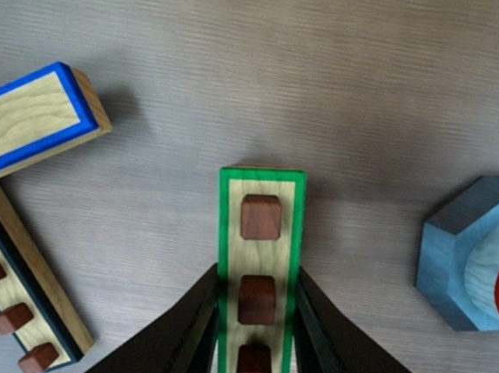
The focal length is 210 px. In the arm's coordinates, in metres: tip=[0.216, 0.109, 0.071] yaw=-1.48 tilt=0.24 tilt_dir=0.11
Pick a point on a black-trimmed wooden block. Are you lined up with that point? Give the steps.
Black-trimmed wooden block: pixel (59, 330)
Spot straight below the gripper: (259, 234)
Gap right in the image: about -0.130 m
Gap up in the image: about -0.068 m
Image right, in the arm's axes = (cos(yaw), sin(yaw)) = (cos(-1.48), sin(-1.48)) = (0.091, -0.996)
Image up, in the arm's axes = (-sin(yaw), cos(yaw)) = (0.996, 0.091)
Move = gap right * image right + gap up * image up = -0.130 * (0.091, -0.996) + (-0.068) * (0.996, 0.091) = (-0.080, 0.123) m
Target = tip + move = (0.216, 0.109) + (-0.080, 0.123) = (0.136, 0.232) m
Length of the move = sqrt((-0.080)^2 + 0.123^2) = 0.147 m
Lined up (within 0.02 m)? 0.147 >= 0.02, so no
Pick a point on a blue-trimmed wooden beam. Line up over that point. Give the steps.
Blue-trimmed wooden beam: pixel (43, 103)
Spot straight below the gripper: (259, 234)
Gap right in the image: about -0.103 m
Gap up in the image: about 0.073 m
Image right, in the arm's axes = (cos(yaw), sin(yaw)) = (cos(-1.48), sin(-1.48)) = (0.091, -0.996)
Image up, in the arm's axes = (-sin(yaw), cos(yaw)) = (0.996, 0.091)
Move = gap right * image right + gap up * image up = -0.103 * (0.091, -0.996) + 0.073 * (0.996, 0.091) = (0.063, 0.109) m
Target = tip + move = (0.216, 0.109) + (0.063, 0.109) = (0.279, 0.218) m
Length of the move = sqrt(0.063^2 + 0.109^2) = 0.126 m
Lined up already (within 0.02 m)? 0.126 >= 0.02, so no
